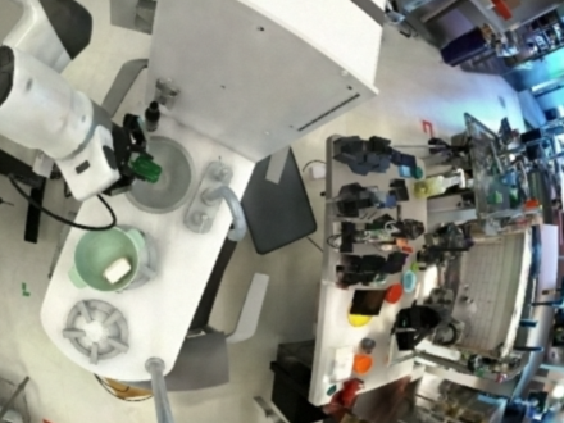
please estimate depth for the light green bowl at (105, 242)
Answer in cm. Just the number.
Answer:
45.5
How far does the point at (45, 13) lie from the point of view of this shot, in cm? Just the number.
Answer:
17.8
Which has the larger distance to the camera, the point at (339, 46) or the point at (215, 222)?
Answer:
point at (215, 222)
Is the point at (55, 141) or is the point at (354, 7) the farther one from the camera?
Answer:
point at (354, 7)
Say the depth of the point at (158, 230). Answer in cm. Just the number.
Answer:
53.9
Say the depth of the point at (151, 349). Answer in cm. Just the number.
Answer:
51.1
